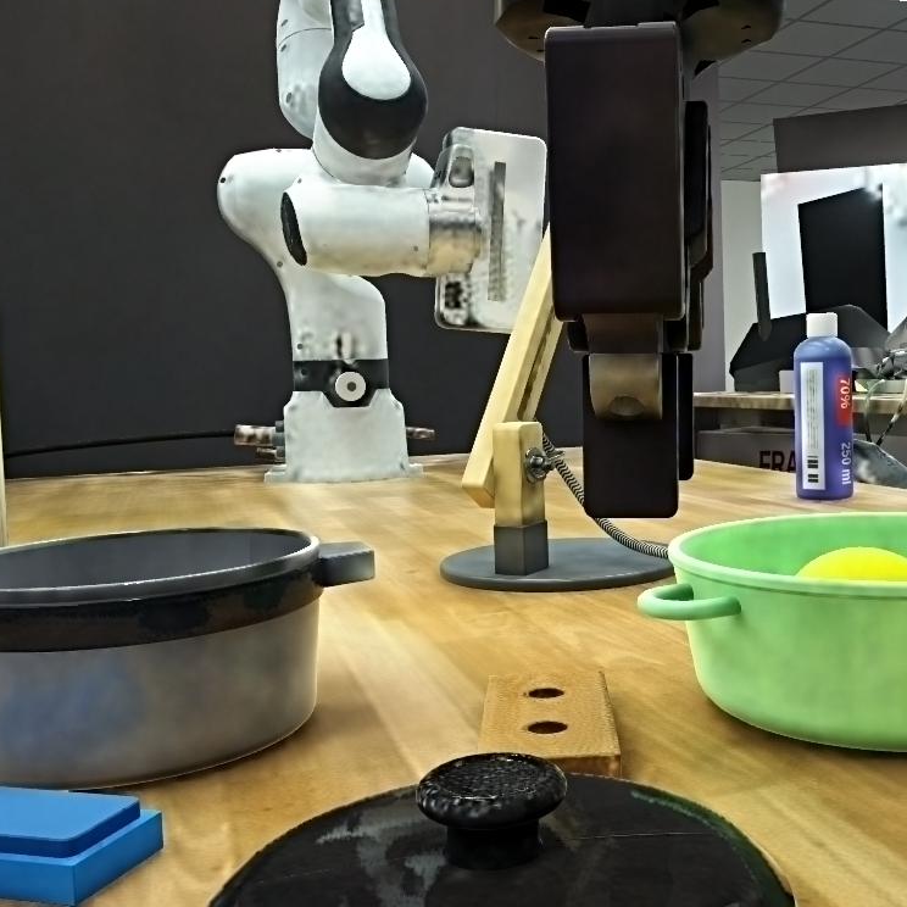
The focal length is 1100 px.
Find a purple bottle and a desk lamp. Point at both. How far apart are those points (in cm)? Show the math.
Purple bottle: pixel (814, 388), depth ~ 95.5 cm
Desk lamp: pixel (596, 565), depth ~ 63.2 cm
Difference in the image plane ~ 21.8 cm
Depth difference = 95.5 - 63.2 = 32.3 cm
Distance = sqrt(difference in the image plane**2 + depth difference**2) = sqrt(21.8**2 + 32.3**2) = 39.0 cm
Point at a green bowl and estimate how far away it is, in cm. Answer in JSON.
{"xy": [850, 685], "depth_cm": 32.5}
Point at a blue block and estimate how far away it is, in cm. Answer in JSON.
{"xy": [24, 828], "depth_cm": 26.1}
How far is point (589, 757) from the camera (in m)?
0.313
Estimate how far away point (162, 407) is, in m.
2.081
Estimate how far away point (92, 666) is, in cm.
31.5
